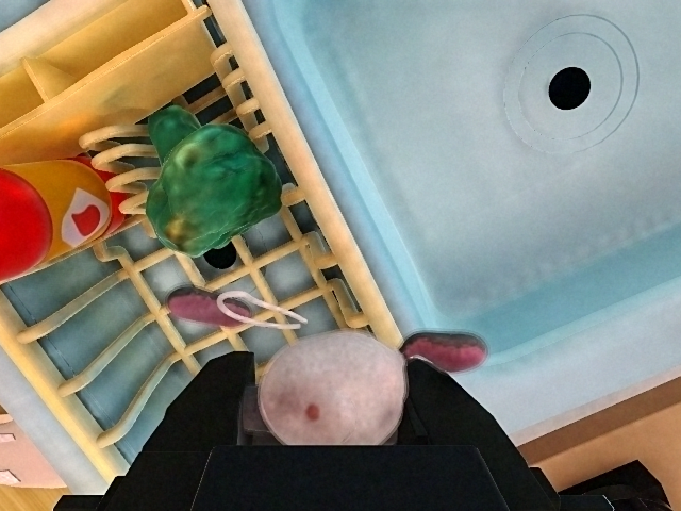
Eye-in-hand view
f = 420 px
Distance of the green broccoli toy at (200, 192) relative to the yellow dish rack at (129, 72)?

about 47 mm

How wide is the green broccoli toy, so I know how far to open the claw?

about 42 mm

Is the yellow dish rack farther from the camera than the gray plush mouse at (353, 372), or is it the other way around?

the yellow dish rack

